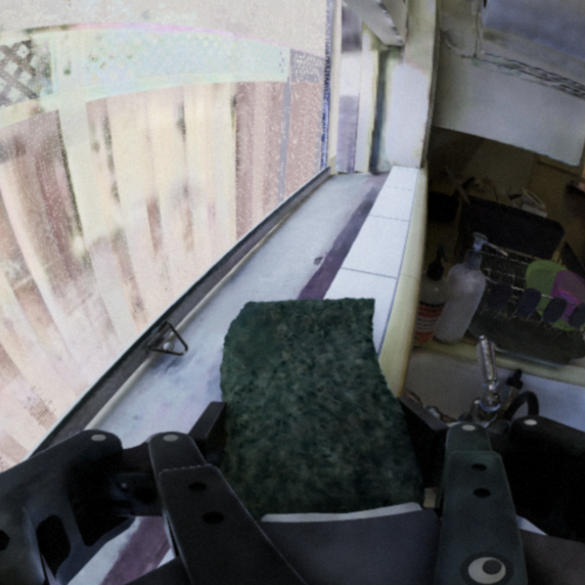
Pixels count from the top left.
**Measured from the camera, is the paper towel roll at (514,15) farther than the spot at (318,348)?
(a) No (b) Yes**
(b) Yes

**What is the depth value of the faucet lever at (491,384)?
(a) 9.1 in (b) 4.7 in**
(a) 9.1 in

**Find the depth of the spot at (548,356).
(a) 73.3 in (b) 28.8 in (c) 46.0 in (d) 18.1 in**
(d) 18.1 in

